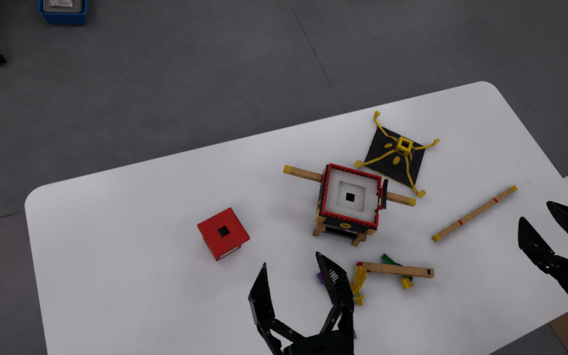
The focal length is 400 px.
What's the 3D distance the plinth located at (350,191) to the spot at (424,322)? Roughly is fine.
29 cm.
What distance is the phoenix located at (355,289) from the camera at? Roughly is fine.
77 cm.
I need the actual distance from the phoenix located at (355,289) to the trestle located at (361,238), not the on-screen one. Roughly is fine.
10 cm.
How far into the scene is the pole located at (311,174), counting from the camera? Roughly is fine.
81 cm.
